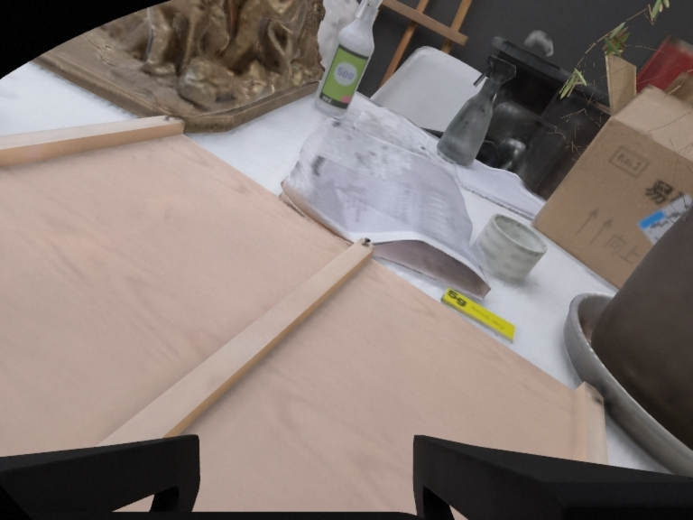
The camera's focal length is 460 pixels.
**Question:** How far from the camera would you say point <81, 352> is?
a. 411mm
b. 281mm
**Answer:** b

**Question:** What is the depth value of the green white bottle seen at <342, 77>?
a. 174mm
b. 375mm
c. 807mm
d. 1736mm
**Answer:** c

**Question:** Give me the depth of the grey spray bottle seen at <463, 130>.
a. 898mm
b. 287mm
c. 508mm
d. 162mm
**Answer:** a

